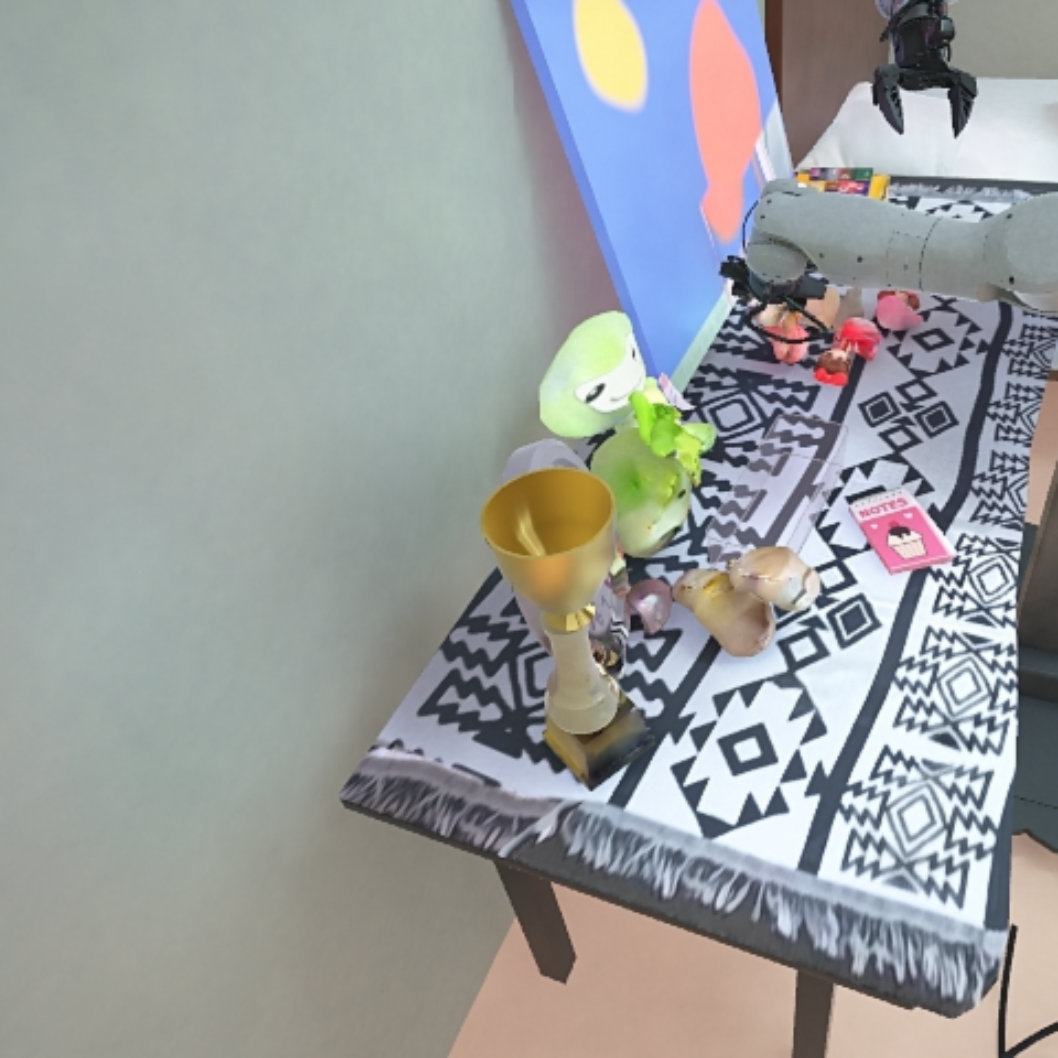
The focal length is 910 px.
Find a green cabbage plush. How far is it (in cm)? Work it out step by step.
Location: (640, 466)
Edges: (597, 448), (689, 504)
Size in the image = √((689 - 597)² + (504 - 448)²) = 108 px
True size ≈ 13.7 cm
Depth = focal length · true size / size in the image = 910 · 13.7 / 108 = 115.4 cm
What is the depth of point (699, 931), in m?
0.792
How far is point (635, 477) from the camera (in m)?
1.053
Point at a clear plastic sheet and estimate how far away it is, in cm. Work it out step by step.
Location: (774, 483)
Edges: (741, 474), (815, 520)
Size in the image = √((815 - 741)² + (520 - 474)²) = 87 px
True size ≈ 10.7 cm
Depth = focal length · true size / size in the image = 910 · 10.7 / 87 = 111.9 cm
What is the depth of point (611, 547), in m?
0.720
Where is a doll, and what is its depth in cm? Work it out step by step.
Location: (832, 373)
Edges: (827, 383), (872, 322)
Size in the image = √((872 - 827)² + (383 - 322)²) = 76 px
True size ≈ 11.5 cm
Depth = focal length · true size / size in the image = 910 · 11.5 / 76 = 137.7 cm
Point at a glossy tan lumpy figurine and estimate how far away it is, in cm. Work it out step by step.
Location: (741, 622)
Edges: (707, 628), (788, 547)
Size in the image = √((788 - 707)² + (628 - 547)²) = 115 px
True size ≈ 12.3 cm
Depth = focal length · true size / size in the image = 910 · 12.3 / 115 = 97.3 cm
